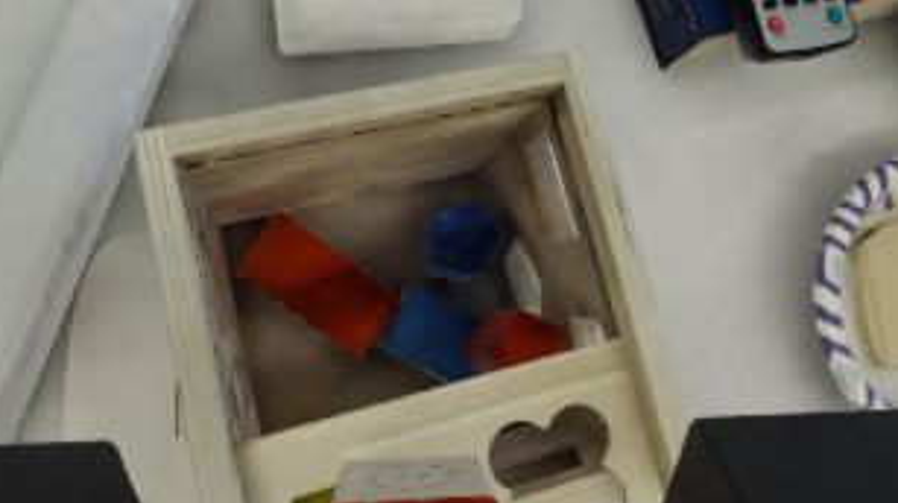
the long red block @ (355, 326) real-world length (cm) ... 6
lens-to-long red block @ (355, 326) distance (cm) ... 32
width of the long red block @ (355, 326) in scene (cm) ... 3
